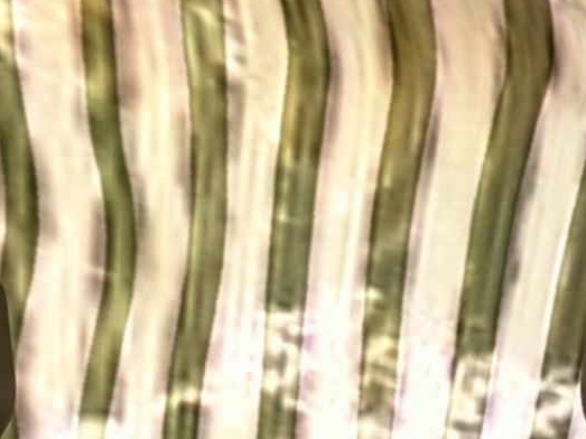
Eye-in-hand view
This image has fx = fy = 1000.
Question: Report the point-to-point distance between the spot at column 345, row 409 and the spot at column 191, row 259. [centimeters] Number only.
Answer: 5.7

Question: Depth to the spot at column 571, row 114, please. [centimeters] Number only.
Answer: 23.7

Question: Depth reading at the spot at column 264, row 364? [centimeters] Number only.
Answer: 25.7

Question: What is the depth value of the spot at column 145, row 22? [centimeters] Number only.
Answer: 23.4

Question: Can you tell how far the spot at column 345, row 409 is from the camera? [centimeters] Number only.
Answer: 26.0

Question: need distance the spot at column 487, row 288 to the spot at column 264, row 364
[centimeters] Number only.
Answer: 6.0

